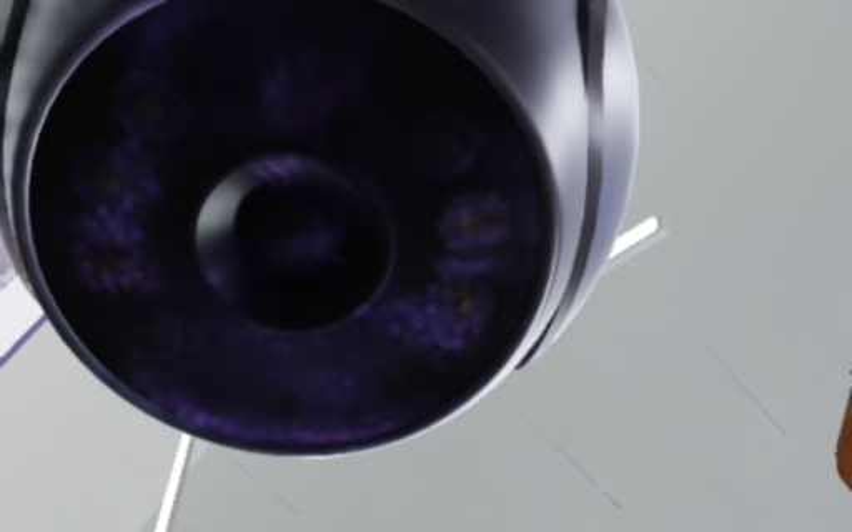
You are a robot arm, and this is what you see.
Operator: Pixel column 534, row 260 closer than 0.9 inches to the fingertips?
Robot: No.
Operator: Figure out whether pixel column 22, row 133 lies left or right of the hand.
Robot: left
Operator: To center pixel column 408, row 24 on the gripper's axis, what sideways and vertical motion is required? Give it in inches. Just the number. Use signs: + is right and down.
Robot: (0.3, -0.8)
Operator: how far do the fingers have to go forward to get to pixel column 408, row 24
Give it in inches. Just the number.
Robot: 1.9
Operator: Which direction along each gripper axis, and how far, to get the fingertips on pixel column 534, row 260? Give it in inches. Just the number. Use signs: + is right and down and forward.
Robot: (0.9, 0.4, 2.0)
